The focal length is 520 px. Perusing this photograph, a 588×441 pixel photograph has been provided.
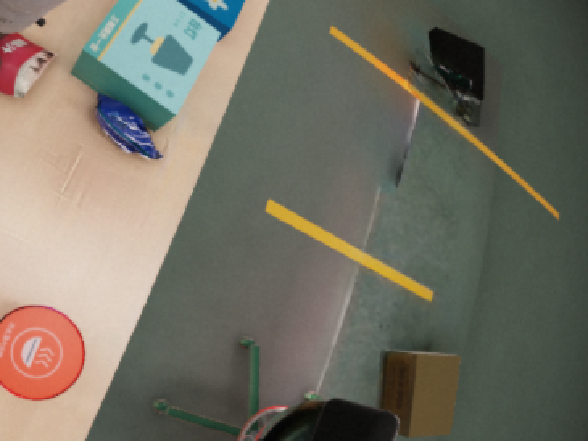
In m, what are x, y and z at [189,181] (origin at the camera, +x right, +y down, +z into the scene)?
(-0.154, -0.058, 0.749)

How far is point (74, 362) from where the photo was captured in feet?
1.74

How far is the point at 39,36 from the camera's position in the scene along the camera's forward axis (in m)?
0.64

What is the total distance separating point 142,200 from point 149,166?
0.167 ft

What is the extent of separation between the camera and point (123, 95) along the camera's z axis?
65.6cm

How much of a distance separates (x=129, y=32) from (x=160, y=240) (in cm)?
29.4

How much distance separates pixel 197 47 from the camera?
0.68 m

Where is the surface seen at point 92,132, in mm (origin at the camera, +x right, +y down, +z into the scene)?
(-279, -121, 671)

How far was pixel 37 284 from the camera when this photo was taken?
0.61 metres

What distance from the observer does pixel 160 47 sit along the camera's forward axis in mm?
643

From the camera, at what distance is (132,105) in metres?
0.67

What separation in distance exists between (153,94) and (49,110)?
0.15 m

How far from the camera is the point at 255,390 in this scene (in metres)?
1.45

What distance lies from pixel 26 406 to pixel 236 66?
60.9cm
